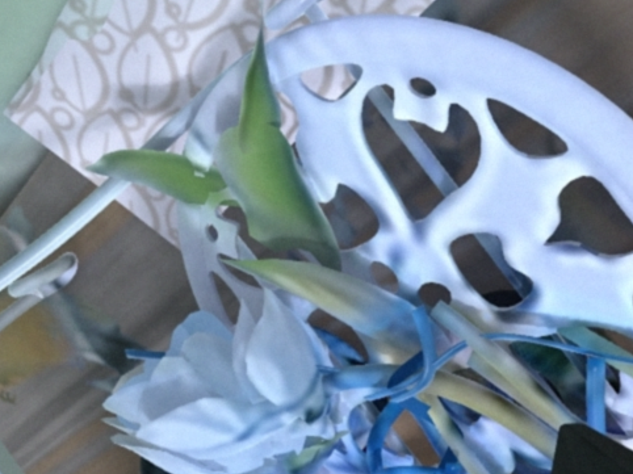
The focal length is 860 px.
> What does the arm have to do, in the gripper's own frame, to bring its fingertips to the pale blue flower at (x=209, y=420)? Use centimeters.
Left by 0.1 centimetres, down by 12.6 centimetres, forward by 16.1 centimetres.
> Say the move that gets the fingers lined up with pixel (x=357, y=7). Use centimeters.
Right by 5.8 centimetres, up by 0.6 centimetres.
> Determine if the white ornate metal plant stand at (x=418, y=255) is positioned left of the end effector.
No.
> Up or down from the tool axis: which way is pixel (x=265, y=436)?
Down.
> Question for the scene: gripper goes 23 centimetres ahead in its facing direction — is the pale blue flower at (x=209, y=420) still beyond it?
No.
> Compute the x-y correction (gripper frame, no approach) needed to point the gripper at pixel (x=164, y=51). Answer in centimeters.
Left by 2.0 centimetres, down by 2.2 centimetres.
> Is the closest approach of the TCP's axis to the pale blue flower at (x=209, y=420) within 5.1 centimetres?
No.
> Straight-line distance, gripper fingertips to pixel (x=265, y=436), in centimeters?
Approximately 21.8 centimetres.
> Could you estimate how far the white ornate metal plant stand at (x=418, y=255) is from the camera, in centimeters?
Approximately 30.8 centimetres.
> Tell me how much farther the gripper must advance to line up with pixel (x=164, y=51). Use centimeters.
Approximately 28.2 centimetres.
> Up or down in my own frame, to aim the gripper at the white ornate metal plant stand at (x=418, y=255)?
Down.
